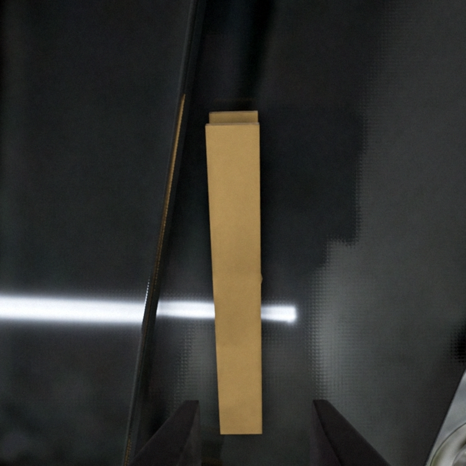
Compared with the jaws, is the spot at pixel (17, 272) on the left or the right? Tell me briefly.
Answer:
Left, I think.
Is the spot at pixel (13, 355) right of the gripper or left of it? Tell me briefly.
Answer:
Easy: left.
How far is the clothespin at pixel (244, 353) from the end of the gripper fingers? Tell me briefly.
Answer:
Something like 2.0 cm.
